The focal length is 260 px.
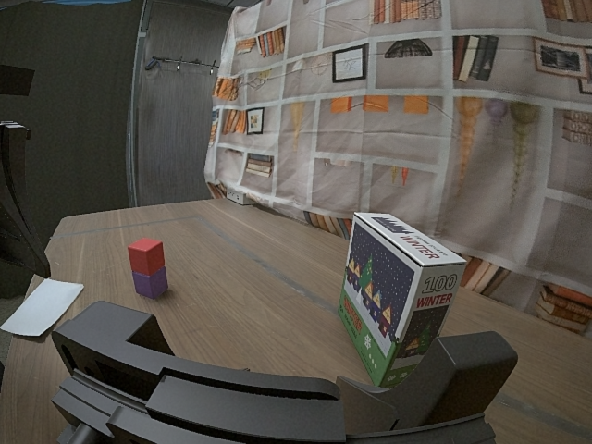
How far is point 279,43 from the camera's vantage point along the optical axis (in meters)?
0.733

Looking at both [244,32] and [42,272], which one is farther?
[244,32]

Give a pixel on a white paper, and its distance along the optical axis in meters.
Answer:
[42, 318], 0.226 meters

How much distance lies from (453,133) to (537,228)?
0.248 meters

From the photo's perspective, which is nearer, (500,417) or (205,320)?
(500,417)

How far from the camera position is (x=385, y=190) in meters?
0.576

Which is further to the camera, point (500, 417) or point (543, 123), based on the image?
point (543, 123)

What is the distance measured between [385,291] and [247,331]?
0.183m

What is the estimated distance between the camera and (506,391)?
0.617 ft

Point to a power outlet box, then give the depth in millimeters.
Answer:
[232, 195], 989 millimeters

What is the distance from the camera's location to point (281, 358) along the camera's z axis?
27.0 cm

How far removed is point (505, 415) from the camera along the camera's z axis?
0.157m

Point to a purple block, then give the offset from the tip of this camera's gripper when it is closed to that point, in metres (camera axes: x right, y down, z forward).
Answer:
(155, 282), offset (-0.210, -0.004, 0.206)

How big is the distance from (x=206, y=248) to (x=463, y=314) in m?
0.530

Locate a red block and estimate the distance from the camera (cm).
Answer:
(140, 256), 32.2 cm

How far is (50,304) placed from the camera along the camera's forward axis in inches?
10.18

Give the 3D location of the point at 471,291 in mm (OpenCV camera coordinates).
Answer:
(354, 141, 425)

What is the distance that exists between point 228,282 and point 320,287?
0.517ft

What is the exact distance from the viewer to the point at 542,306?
1.033 feet

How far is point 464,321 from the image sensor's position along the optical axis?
33.6cm

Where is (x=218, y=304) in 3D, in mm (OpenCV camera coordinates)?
(-115, 123, 359)
